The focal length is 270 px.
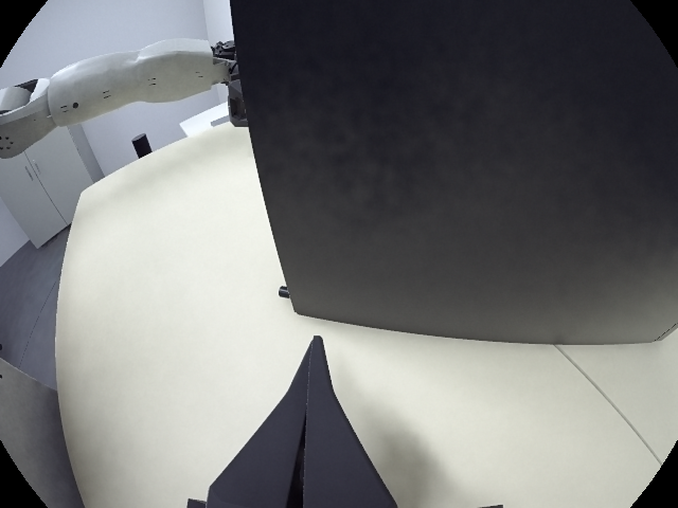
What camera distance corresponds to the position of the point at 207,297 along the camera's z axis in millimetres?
206

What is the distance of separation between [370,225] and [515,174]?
6.5cm

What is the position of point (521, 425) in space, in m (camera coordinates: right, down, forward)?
(0.129, 0.122, 0.129)

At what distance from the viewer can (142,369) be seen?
158 mm

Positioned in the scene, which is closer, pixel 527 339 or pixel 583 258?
pixel 583 258

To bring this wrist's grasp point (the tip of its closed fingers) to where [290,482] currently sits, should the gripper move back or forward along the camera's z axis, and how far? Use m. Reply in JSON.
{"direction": "back", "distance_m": 0.067}

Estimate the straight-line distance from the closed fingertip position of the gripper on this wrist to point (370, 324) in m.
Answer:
0.081

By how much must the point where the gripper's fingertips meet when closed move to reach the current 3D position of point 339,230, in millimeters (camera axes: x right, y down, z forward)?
(10, -51, 10)

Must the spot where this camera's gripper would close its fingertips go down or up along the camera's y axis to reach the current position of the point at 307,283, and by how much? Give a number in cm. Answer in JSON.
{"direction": "up", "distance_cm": 2.2}

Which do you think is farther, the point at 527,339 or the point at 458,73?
the point at 527,339

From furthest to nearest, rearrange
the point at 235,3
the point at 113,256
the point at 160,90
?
1. the point at 160,90
2. the point at 113,256
3. the point at 235,3

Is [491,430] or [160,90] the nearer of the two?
[491,430]

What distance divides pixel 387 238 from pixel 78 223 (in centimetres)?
47.8

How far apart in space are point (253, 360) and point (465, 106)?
0.619ft

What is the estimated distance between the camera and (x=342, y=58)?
0.066m

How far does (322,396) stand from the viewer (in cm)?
7.2

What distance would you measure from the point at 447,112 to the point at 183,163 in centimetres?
42.9

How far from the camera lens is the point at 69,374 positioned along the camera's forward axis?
14.0 centimetres

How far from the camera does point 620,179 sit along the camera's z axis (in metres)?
0.063

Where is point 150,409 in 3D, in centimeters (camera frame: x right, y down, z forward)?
(-13.9, 11.5, 13.8)

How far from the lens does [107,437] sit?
11.4cm

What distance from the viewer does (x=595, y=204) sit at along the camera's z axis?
7.5 centimetres

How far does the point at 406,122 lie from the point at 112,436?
10.68 inches

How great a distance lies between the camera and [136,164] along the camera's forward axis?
394mm

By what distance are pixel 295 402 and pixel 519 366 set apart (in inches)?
7.13

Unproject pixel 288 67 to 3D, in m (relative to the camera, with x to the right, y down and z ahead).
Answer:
(-0.016, -0.060, 0.070)

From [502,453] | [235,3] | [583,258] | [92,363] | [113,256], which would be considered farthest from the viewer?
[113,256]
